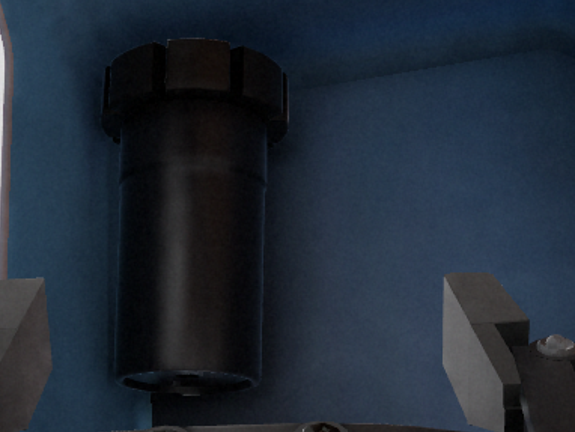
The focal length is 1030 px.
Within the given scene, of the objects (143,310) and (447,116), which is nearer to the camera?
(143,310)

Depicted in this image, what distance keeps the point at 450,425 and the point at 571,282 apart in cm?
5.4

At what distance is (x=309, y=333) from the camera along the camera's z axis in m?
0.302

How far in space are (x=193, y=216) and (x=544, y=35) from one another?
13.4 centimetres

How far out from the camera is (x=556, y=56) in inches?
12.89

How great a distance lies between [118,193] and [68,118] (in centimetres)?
4.0

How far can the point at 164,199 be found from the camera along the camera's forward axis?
276 mm

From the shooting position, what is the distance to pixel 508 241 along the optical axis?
0.304 metres

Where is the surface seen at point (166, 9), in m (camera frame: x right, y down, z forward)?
(-0.036, -0.062, 0.306)

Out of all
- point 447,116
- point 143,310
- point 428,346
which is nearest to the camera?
point 143,310

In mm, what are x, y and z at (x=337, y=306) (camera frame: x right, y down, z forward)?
(15, 26, 304)

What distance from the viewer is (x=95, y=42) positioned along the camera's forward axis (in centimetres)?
30.5

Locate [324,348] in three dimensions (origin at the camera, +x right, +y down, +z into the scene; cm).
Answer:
(1.1, 3.8, 29.9)

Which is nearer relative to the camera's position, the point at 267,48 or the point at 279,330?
the point at 279,330

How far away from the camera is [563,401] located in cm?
11.7

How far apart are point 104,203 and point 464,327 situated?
18.0 centimetres

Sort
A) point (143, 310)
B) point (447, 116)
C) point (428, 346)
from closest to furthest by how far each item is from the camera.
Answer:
point (143, 310) → point (428, 346) → point (447, 116)

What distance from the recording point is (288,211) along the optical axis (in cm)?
31.9

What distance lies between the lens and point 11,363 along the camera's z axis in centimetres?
13.2

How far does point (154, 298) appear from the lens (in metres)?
0.268

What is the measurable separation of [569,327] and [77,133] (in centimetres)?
14.8

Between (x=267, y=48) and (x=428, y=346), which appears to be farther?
(x=267, y=48)

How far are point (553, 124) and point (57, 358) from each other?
0.166 meters
